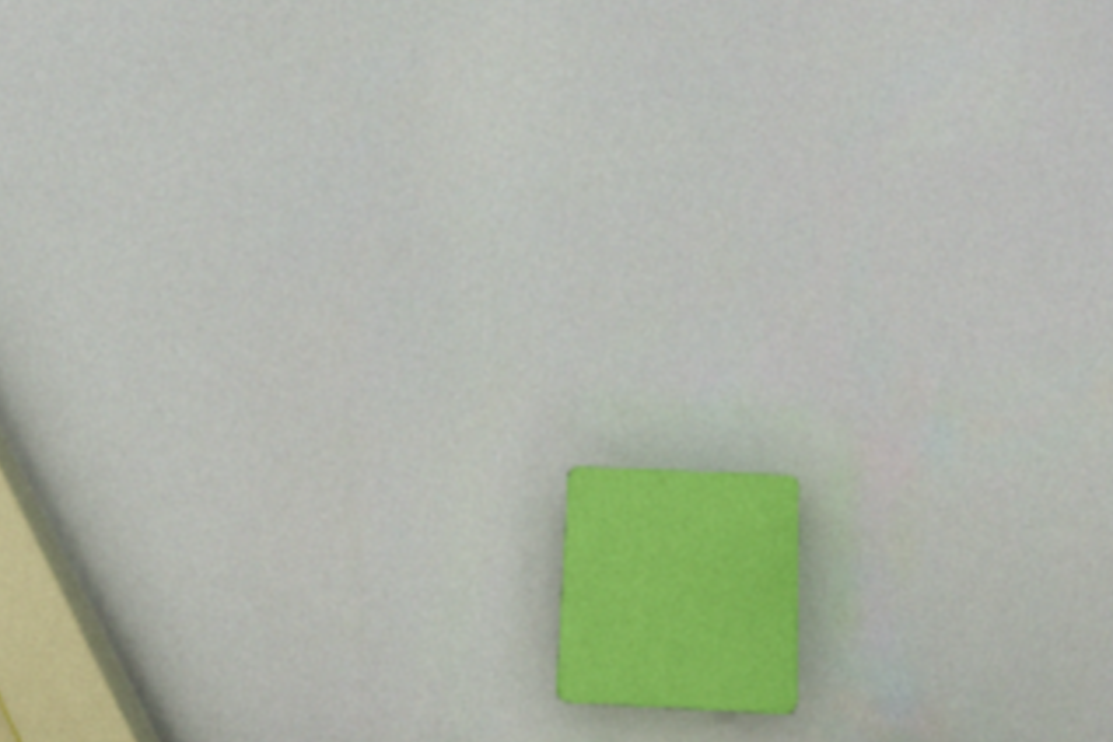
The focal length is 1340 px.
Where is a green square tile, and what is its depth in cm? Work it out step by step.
Position in the image: (701, 596)
Edges: (675, 709), (685, 469)
Apparent size = √((685 − 675)² + (709 − 469)²) = 240 px
Real size ≈ 2.5 cm
Distance = focal length × real size / apparent size = 1340 × 2.5 / 240 = 14.0 cm
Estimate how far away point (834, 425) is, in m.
0.149
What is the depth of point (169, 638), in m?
0.148
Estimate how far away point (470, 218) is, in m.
0.159
